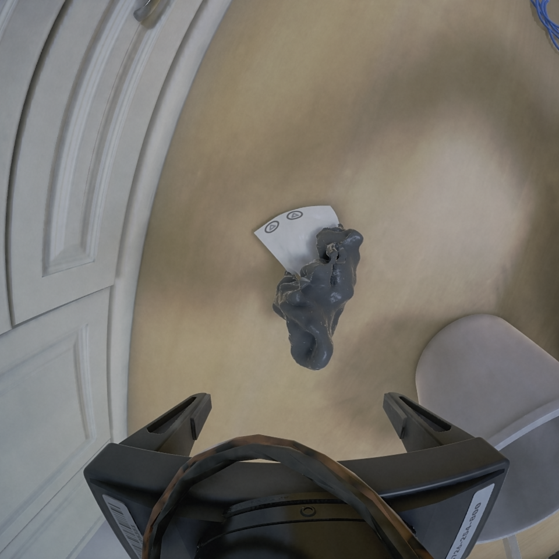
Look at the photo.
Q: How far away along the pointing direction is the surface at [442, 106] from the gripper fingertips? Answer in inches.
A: That'd be 6.9 inches.
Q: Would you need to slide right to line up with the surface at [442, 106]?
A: yes
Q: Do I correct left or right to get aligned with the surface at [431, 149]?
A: I'm going with right.
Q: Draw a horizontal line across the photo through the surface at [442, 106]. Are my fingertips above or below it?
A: The fingertips appear below the surface at [442, 106] in the photo.
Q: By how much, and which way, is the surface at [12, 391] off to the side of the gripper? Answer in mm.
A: 343 millimetres left to line up with the surface at [12, 391].
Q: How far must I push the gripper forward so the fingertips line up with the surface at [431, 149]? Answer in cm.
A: The surface at [431, 149]: 19.2 centimetres.
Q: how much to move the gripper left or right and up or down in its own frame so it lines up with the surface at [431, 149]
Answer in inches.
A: To center the surface at [431, 149] on the tool axis, the gripper moves 7.0 inches right and 8.8 inches up.
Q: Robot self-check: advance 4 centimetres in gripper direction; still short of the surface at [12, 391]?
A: yes
